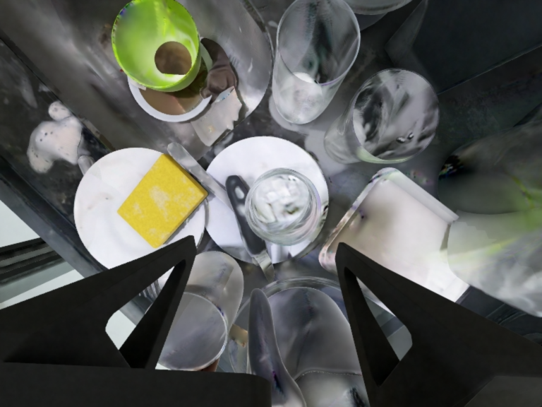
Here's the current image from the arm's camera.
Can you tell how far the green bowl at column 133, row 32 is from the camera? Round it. The green bowl at column 133, row 32 sits about 35 centimetres away.
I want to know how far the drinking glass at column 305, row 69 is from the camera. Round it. About 24 centimetres from the camera.
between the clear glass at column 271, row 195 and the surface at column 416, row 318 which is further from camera The clear glass at column 271, row 195 is further away.
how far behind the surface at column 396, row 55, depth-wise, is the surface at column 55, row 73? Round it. Around 6 centimetres, I think.
